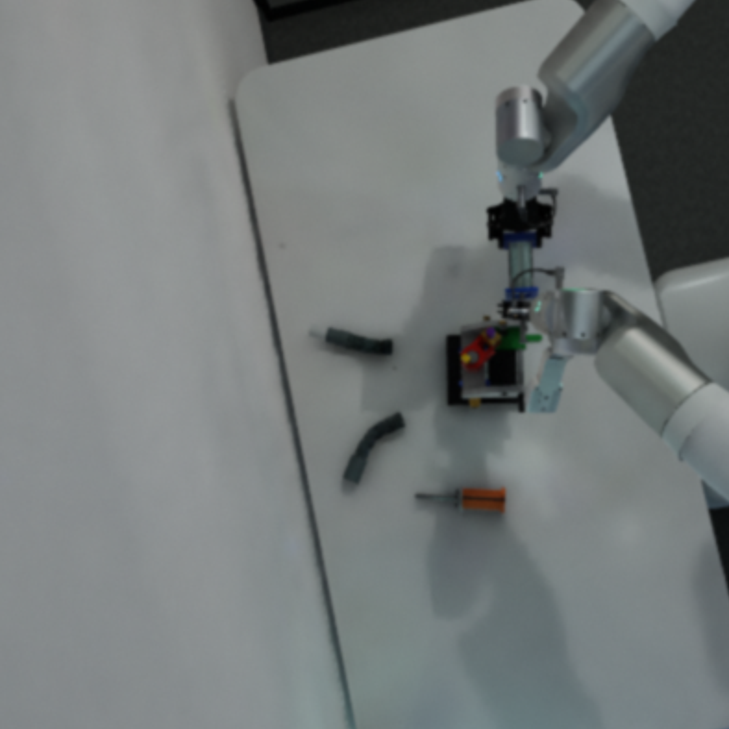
[request] Estimate how far from the lens point (535,426) is.
[reply] Roughly 1.82 m.
[request] From where this photo was taken, how far away is point (304,165)?
[reply] It's about 1.95 m away.
[request] How far into the scene is point (694,37), counting from the camera?
[reply] It's about 2.67 m away.
[request] depth check: point (134,106) vs point (289,228), which is farther
[reply] The farther one is point (289,228).
[request] Could you tell me how far apart point (535,426) and point (531,50) really are?
[reply] Looks like 0.62 m.
[request] Can you tell how far point (613,700) is from the camera?
[reply] Maybe 1.73 m.
